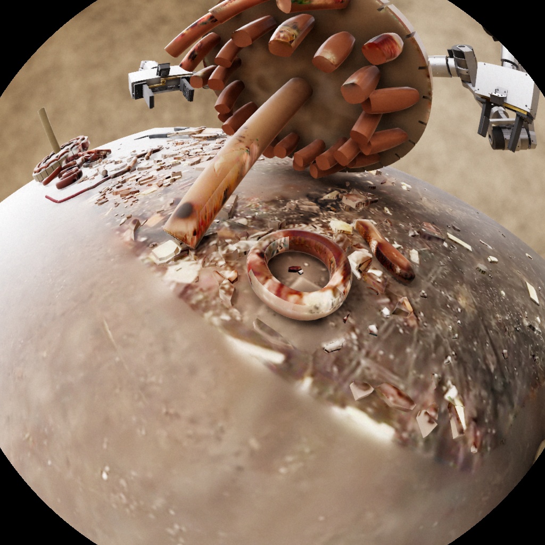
the pliers @ (191, 132) depth beyond the spot at pixel (81, 254) - 20.3 centimeters
camera-to-reddish-brown coil @ (76, 174) distance - 19.6 centimeters
range to the spot at pixel (456, 260) - 9.8 centimeters
